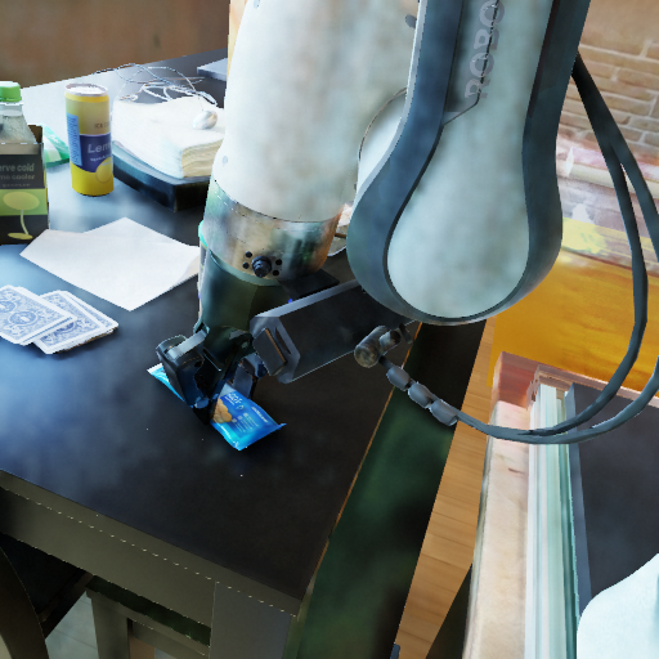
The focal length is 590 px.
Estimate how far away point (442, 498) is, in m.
1.446
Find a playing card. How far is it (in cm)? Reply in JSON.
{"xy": [64, 335], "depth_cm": 56.3}
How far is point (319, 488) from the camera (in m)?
0.468
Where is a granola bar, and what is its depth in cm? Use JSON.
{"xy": [249, 418], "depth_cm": 50.3}
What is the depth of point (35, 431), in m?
0.470
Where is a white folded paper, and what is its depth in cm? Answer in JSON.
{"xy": [88, 259], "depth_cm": 69.0}
